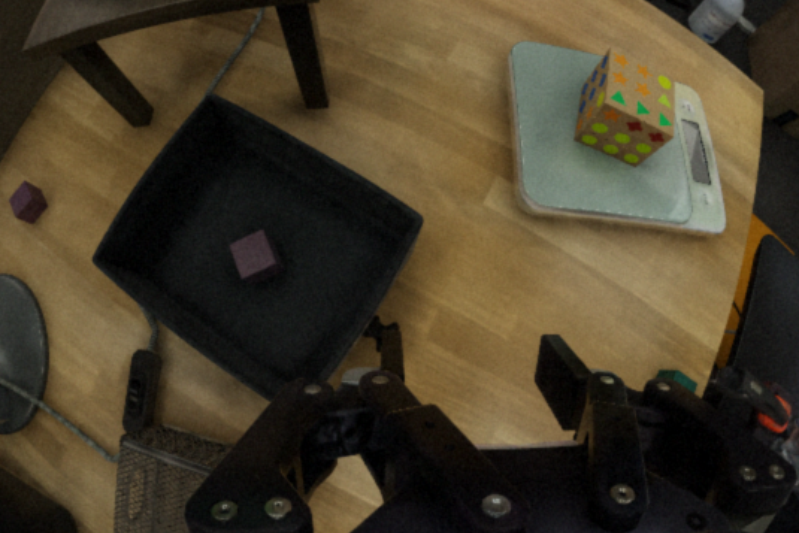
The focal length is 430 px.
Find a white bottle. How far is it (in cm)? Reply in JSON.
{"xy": [725, 14], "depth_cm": 99.3}
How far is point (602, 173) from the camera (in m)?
0.286
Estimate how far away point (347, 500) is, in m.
0.280
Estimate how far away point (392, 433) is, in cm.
9.6
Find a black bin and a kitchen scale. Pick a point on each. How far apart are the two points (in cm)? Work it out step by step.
Black bin: at (181, 220), depth ≈ 29.2 cm
Kitchen scale: at (672, 203), depth ≈ 28.5 cm
Gap across the image ≈ 37.7 cm
Depth gap = 29.2 - 28.5 = 0.7 cm
Straight-line distance = sqrt(gap across the image^2 + depth gap^2) = sqrt(37.7^2 + 0.7^2) = 37.7 cm
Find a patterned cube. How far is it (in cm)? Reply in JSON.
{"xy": [627, 97], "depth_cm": 23.6}
